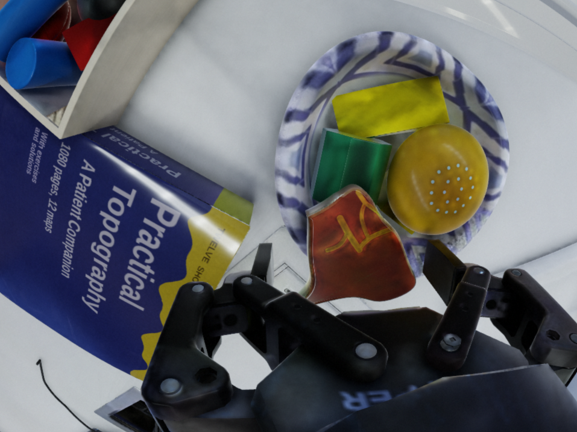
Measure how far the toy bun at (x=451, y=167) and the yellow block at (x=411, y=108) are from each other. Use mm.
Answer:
40mm
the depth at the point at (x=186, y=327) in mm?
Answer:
85mm
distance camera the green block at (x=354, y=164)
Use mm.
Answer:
150mm
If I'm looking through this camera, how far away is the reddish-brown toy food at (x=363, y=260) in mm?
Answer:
160mm
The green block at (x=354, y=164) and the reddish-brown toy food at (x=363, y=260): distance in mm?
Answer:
53mm
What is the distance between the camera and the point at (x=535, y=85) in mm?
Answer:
166mm
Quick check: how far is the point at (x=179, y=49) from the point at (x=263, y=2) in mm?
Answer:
60mm
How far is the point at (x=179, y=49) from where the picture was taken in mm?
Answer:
160mm
